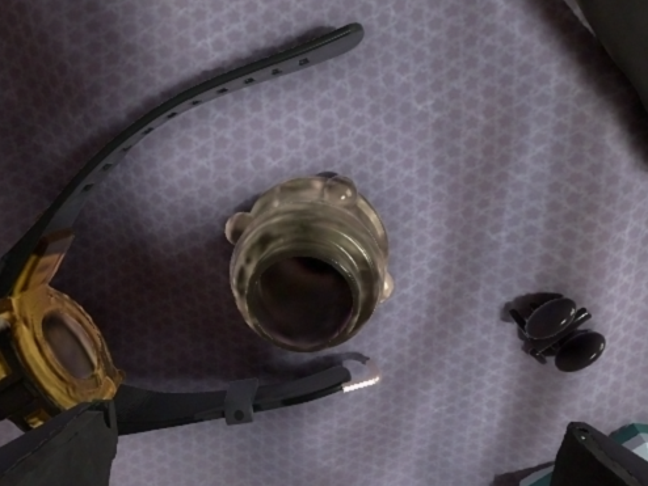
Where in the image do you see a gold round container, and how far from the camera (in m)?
(340, 256), 0.136 m

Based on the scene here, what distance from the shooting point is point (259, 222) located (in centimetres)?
14.4

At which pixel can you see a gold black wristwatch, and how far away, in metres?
(45,353), 0.148 metres

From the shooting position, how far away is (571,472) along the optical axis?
85 mm

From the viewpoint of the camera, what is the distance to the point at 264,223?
5.56 inches

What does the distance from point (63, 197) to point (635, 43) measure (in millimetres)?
143

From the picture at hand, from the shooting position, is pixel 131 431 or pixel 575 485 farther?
pixel 131 431

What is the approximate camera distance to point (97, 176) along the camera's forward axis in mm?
150

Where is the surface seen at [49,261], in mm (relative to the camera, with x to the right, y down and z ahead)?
(-75, 5, 153)

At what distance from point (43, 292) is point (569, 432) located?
0.464 feet

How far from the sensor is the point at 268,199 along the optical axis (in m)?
0.16

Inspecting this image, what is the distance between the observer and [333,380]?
0.17 m

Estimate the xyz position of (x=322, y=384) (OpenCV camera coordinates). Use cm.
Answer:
(-0.1, 4.2, 16.8)

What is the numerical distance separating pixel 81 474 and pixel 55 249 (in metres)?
0.09

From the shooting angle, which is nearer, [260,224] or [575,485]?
[575,485]

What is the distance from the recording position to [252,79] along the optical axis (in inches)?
5.82

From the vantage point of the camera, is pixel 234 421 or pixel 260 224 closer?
pixel 260 224

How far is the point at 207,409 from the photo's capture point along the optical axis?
0.17 m

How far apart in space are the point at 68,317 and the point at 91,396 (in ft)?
0.08

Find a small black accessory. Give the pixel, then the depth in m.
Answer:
(580, 356), 0.157 m
